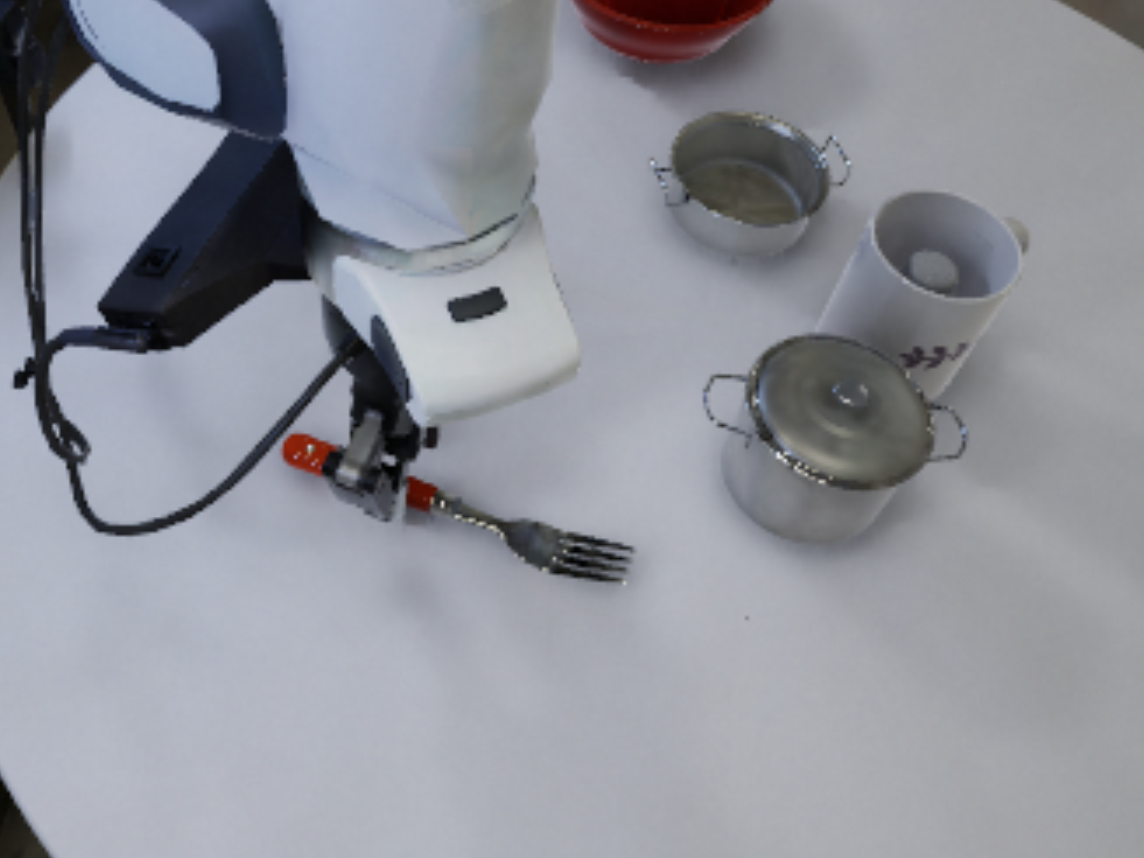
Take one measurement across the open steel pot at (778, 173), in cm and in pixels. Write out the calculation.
True size ≈ 10.1 cm
Edge pixels: (694, 119), (804, 229)
Apparent size = sqrt((804 - 694)^2 + (229 - 119)^2) = 156 px
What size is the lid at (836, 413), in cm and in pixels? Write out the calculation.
True size ≈ 9.3 cm
Edge pixels: (752, 413), (933, 413)
Apparent size = 933 - 752 = 181 px
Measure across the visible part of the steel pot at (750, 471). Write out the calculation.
True size ≈ 10.5 cm
Edge pixels: (703, 407), (857, 532)
Apparent size = sqrt((857 - 703)^2 + (532 - 407)^2) = 198 px
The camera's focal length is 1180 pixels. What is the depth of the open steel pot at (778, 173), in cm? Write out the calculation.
Distance = focal length * true size / apparent size = 1180 * 10.1 / 156 = 76.4 cm
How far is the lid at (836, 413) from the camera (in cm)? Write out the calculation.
Distance = focal length * true size / apparent size = 1180 * 9.3 / 181 = 60.6 cm
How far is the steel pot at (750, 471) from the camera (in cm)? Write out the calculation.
Distance = focal length * true size / apparent size = 1180 * 10.5 / 198 = 62.6 cm
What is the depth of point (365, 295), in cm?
41.5
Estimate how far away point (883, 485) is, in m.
0.566
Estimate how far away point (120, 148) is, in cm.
76.4
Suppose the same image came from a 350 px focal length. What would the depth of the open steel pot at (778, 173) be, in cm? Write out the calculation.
Distance = focal length * true size / apparent size = 350 * 10.1 / 156 = 22.7 cm
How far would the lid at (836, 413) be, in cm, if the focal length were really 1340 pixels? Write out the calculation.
Distance = focal length * true size / apparent size = 1340 * 9.3 / 181 = 68.9 cm
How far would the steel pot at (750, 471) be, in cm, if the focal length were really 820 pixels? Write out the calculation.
Distance = focal length * true size / apparent size = 820 * 10.5 / 198 = 43.5 cm
